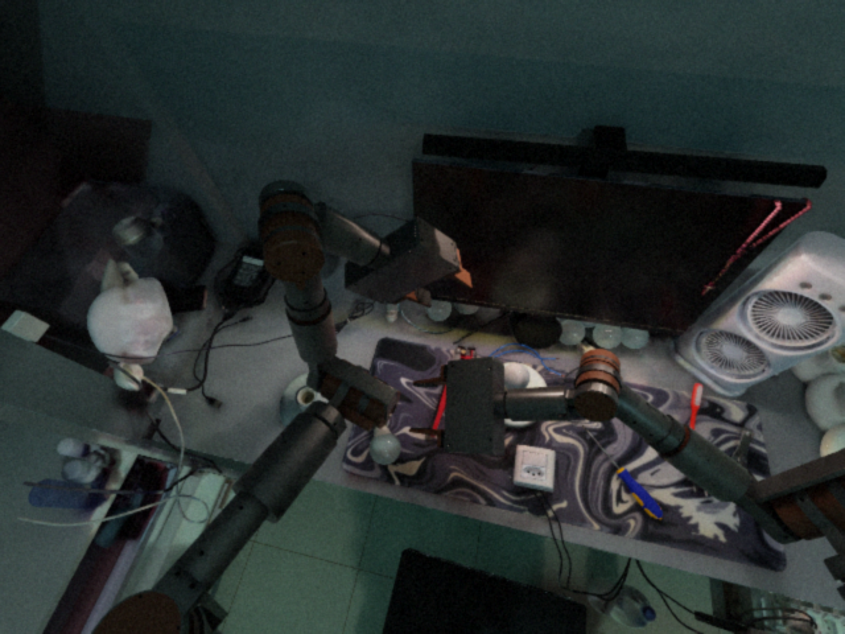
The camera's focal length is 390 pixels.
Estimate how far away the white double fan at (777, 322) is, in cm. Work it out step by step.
Real size ≈ 15.6 cm
Edge pixels: (746, 282), (805, 359)
Apparent size = √((805 - 746)² + (359 - 282)²) = 97 px
Depth = focal length × real size / apparent size = 390 × 15.6 / 97 = 62.7 cm
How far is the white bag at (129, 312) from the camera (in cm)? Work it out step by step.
Real size ≈ 15.6 cm
Edge pixels: (95, 299), (171, 329)
Apparent size = √((171 - 95)² + (329 - 299)²) = 82 px
Depth = focal length × real size / apparent size = 390 × 15.6 / 82 = 74.2 cm
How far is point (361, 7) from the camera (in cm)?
50.5
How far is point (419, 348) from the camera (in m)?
0.888
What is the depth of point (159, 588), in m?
0.413
